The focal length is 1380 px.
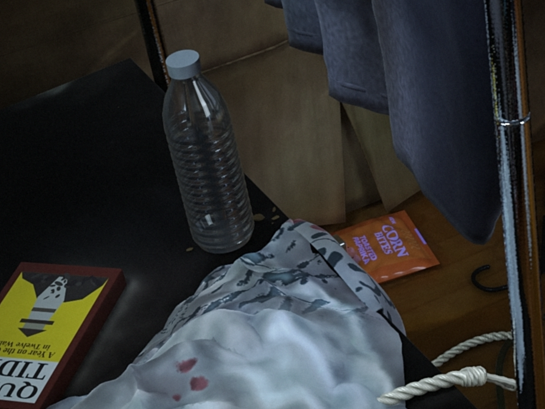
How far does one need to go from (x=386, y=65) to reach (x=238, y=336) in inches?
9.45

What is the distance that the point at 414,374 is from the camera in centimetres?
112.5

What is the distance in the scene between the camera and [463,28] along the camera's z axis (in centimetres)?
90.6

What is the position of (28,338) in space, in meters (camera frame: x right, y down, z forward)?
(-0.214, 0.118, 1.214)

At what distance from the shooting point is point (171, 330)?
1191 mm

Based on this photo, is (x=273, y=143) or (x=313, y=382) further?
(x=273, y=143)

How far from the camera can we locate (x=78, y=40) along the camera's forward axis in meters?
1.728

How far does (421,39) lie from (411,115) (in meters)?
0.078

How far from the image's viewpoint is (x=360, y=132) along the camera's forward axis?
1962 mm

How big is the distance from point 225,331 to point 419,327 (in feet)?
2.591

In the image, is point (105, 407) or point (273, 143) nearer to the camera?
point (105, 407)

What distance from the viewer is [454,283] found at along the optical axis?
190.2 centimetres

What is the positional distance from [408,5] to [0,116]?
72.0 cm

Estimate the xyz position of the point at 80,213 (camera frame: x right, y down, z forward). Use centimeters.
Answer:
(-19.3, 0.9, 139.0)

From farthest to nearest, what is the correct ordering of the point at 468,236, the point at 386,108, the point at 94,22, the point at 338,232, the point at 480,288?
the point at 338,232 → the point at 480,288 → the point at 94,22 → the point at 386,108 → the point at 468,236

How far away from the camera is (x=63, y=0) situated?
69.46 inches

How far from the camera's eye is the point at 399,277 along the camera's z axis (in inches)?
75.48

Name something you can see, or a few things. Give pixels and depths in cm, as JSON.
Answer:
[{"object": "rope cord", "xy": [470, 376], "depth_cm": 109.7}, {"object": "water bottle", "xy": [207, 176], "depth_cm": 123.4}, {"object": "yellow book", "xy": [39, 352], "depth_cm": 119.6}]
